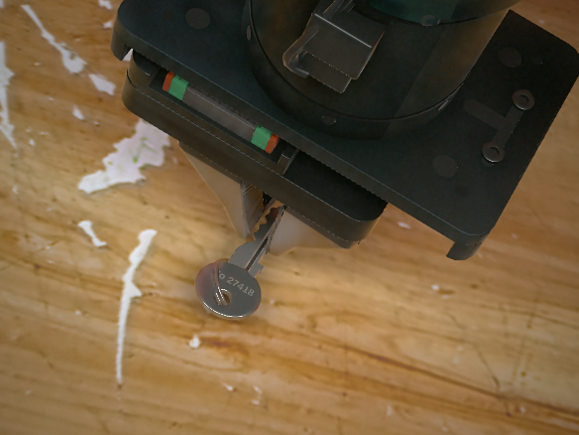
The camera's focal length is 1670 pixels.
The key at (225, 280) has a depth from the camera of 47.4 cm.
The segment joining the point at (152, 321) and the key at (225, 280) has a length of 2.7 cm.
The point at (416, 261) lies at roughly 51.6 cm from the camera.
